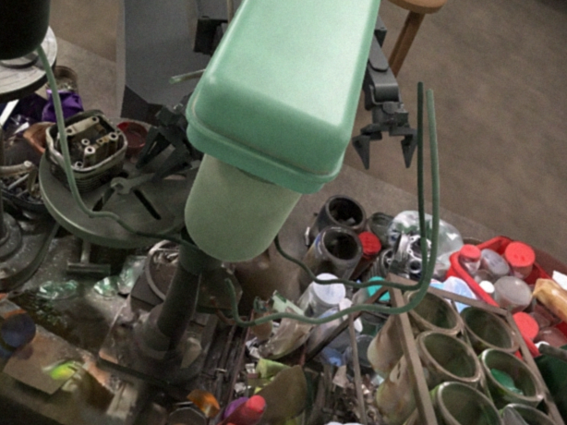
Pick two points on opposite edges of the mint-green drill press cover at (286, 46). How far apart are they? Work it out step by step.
True size ~ 16.1 cm
Edge pixels: (227, 29), (364, 70)
Size in pixels = sqrt((364 - 227)**2 + (70 - 29)**2) = 143 px
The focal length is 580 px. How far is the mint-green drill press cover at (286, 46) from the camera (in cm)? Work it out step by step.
Depth = focal length * true size / size in pixels = 580 * 16.1 / 143 = 65.3 cm
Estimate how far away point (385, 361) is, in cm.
116.2
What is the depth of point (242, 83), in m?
0.57
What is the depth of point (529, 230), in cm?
207.5
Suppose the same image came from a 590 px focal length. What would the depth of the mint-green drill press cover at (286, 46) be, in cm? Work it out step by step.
Depth = focal length * true size / size in pixels = 590 * 16.1 / 143 = 66.4 cm
